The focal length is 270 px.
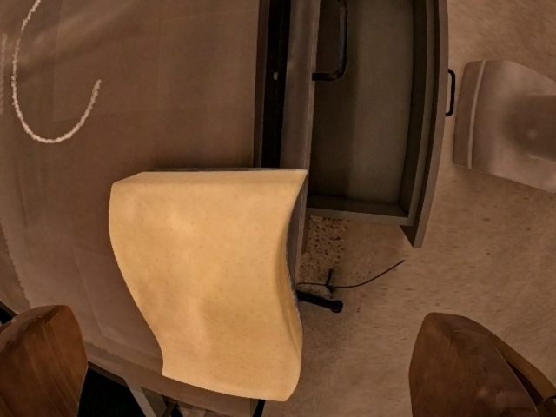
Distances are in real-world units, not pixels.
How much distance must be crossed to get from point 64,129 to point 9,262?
0.197 m

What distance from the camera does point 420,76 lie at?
16.96 inches

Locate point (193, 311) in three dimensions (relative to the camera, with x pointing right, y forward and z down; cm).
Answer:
(-3.4, 10.0, 4.1)

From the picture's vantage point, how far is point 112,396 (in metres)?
0.890

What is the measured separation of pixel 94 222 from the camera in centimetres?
13.4

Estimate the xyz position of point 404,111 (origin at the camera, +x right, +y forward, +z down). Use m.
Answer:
(0.267, 0.510, -0.204)

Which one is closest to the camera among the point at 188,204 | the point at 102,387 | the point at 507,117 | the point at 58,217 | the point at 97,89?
the point at 188,204

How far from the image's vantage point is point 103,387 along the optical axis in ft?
2.772

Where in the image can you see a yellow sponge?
[234,295]

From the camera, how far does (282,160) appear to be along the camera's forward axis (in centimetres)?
22.8

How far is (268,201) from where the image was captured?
3.17 inches

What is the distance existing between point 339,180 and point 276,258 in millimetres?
518

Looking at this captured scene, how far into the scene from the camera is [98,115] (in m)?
0.112

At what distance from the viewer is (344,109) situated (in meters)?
0.533

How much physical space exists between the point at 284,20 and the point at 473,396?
0.276 metres

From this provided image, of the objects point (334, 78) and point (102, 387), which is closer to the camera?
point (334, 78)

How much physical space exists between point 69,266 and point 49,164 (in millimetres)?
73

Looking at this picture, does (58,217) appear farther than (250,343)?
Yes
